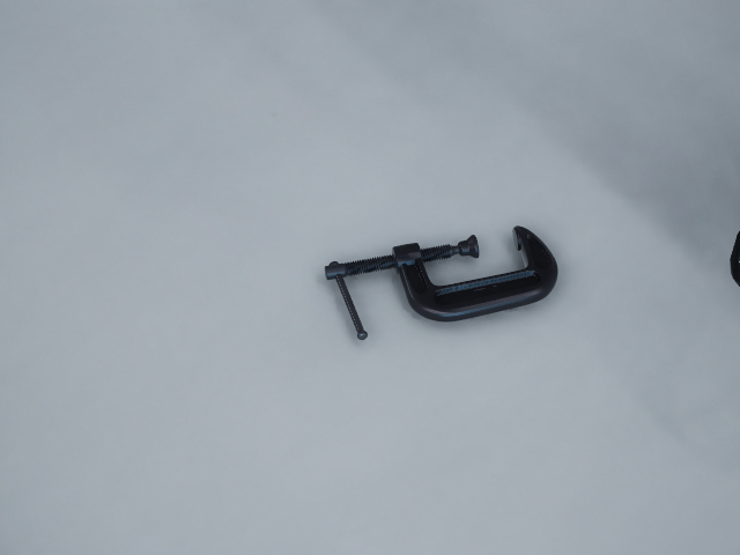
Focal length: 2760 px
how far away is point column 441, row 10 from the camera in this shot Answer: 1.81m.
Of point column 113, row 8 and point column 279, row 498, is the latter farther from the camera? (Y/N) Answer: N.
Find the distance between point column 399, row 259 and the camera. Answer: 1.64m.
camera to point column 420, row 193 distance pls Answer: 1.70m.
